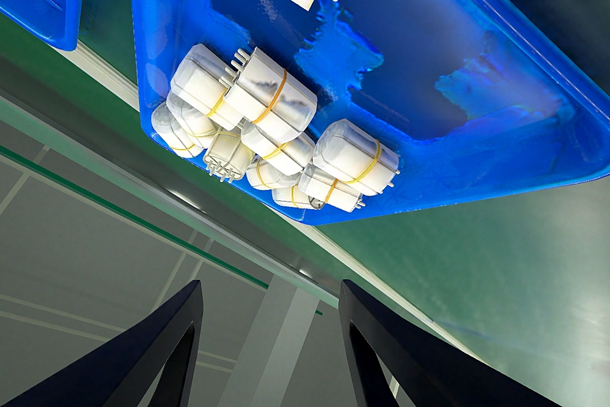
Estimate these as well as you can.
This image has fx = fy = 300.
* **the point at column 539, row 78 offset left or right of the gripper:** 0.13 meters right
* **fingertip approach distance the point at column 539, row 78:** 0.07 meters
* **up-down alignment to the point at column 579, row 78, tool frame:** 0.07 meters up
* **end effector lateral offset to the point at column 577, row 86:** 0.12 meters right
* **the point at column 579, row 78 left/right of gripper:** right
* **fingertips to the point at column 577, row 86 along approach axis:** 0.03 meters
